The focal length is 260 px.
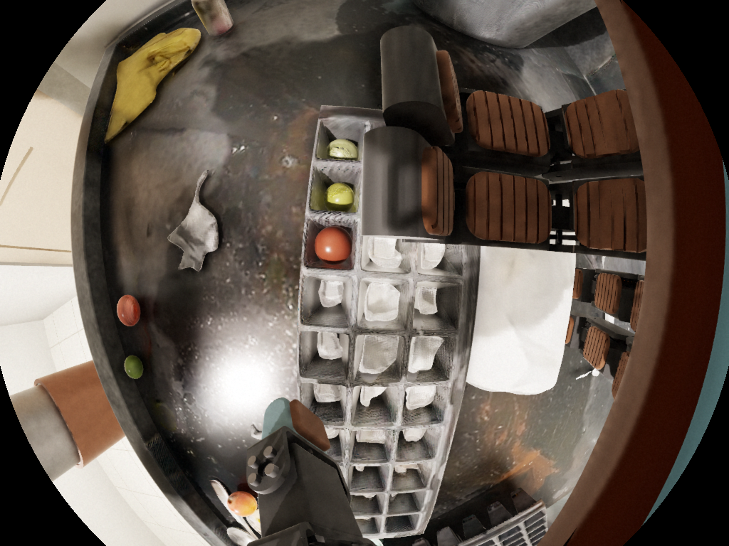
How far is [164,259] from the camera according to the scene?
152mm

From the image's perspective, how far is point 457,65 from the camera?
0.163 m

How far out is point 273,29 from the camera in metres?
0.155

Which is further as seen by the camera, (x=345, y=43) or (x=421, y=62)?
(x=345, y=43)

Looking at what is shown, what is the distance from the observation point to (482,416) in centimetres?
16.3

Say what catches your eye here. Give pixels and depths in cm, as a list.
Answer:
- yellow cloth (177,46): 13.5 cm
- red cherry tomato (339,247): 12.3 cm

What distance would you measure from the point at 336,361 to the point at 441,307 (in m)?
0.066

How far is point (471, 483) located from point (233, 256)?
269mm

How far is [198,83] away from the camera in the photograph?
0.152 metres

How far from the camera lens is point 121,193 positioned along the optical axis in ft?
0.489

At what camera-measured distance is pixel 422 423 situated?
0.122 metres

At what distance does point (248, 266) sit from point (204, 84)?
0.173m

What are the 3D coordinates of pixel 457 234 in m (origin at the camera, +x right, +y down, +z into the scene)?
(0.024, -0.010, 0.064)

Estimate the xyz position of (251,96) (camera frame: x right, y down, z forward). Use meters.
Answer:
(-0.088, -0.137, 0.155)

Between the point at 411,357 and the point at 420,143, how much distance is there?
113mm

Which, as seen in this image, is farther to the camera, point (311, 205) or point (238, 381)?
point (238, 381)

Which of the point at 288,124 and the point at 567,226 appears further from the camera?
the point at 288,124

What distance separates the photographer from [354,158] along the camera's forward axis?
0.132 m
